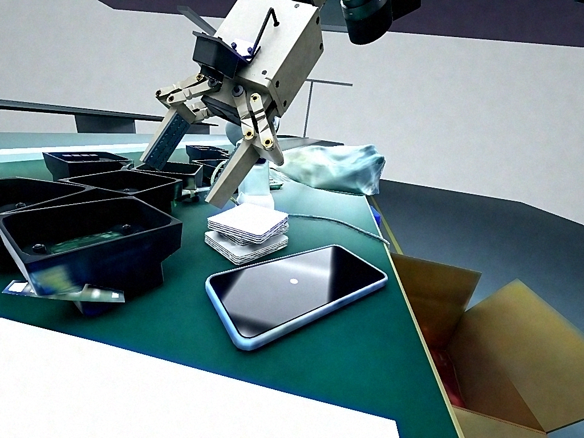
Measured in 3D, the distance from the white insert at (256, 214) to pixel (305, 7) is 201 mm.
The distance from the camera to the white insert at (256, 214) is 285 mm.
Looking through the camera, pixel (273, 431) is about 110 mm away.
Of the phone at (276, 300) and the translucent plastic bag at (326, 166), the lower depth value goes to the phone.
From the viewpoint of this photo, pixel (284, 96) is 208 mm away.
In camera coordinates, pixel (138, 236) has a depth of 169 mm.
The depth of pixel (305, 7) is 192 mm.
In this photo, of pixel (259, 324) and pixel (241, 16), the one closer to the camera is pixel (259, 324).
